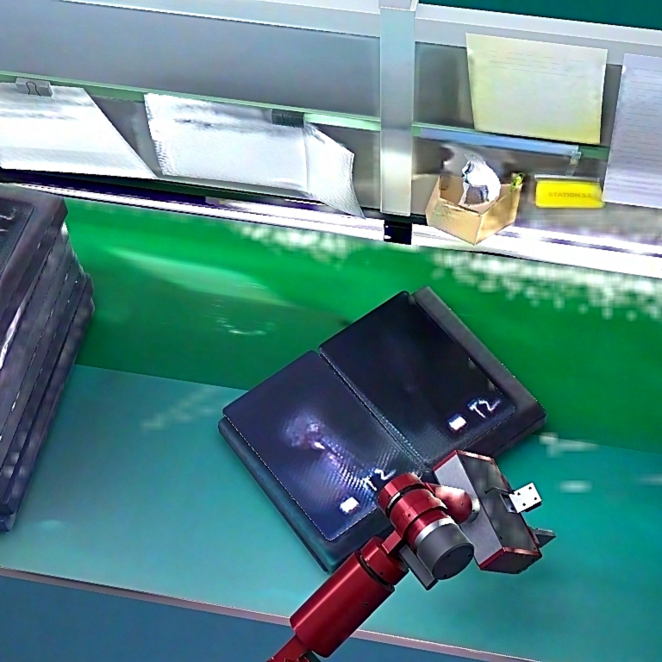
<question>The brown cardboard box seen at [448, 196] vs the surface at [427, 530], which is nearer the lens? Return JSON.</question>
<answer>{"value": "surface at [427, 530]"}</answer>
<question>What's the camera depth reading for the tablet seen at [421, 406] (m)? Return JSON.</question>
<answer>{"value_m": 1.88}</answer>
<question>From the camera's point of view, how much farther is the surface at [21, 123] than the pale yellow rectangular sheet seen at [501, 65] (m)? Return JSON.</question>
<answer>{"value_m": 0.30}</answer>
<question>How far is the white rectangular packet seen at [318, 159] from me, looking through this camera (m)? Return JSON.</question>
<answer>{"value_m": 1.95}</answer>
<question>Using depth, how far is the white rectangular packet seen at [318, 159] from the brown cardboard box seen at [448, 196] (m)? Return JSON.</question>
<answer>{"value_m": 0.20}</answer>
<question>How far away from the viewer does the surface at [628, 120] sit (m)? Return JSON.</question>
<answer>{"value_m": 1.75}</answer>
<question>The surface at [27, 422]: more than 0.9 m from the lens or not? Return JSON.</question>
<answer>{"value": true}</answer>
